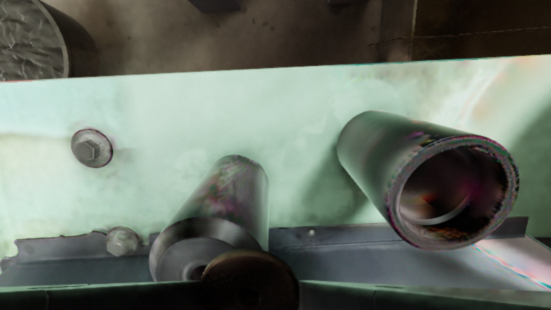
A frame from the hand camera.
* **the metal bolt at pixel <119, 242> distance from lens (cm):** 19.7
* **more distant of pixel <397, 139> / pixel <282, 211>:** pixel <282, 211>
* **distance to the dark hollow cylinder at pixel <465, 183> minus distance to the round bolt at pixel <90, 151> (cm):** -6.0
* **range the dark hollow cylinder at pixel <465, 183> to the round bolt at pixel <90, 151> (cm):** 23.9
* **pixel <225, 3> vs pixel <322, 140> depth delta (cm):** 57.1
